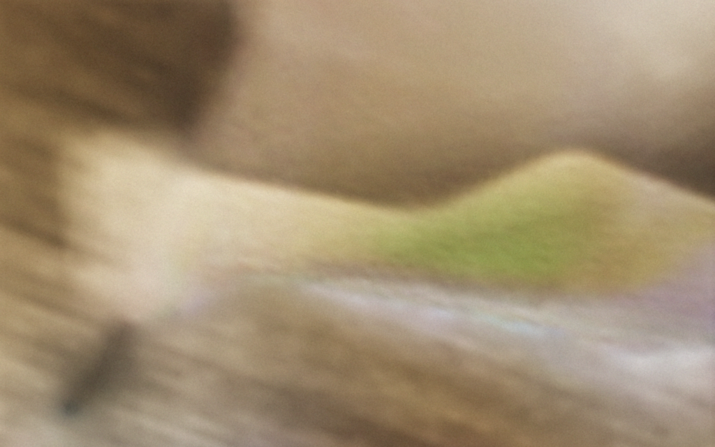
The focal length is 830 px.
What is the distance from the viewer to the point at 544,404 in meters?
0.110

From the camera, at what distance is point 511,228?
100mm

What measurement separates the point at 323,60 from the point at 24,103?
0.034 m

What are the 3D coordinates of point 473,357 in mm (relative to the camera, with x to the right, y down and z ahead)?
(15, 17, 107)

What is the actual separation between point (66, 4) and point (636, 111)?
0.064 m

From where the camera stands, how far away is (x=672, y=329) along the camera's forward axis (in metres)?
0.105

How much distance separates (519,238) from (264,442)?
4.4 centimetres

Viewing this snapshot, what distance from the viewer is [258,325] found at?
0.105 meters

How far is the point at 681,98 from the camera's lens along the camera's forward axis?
0.306ft

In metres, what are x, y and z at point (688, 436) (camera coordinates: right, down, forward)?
(0.044, 0.029, 0.111)

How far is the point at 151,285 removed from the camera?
103 millimetres

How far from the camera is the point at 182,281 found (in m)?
0.103

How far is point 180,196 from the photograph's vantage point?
9.9 cm

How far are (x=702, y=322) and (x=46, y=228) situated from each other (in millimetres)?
82

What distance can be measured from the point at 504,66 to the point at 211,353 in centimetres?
5.1

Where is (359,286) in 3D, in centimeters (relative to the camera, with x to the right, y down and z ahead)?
(0.0, 0.8, 10.3)

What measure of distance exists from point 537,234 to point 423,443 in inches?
1.31

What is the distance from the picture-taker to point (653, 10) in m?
0.090
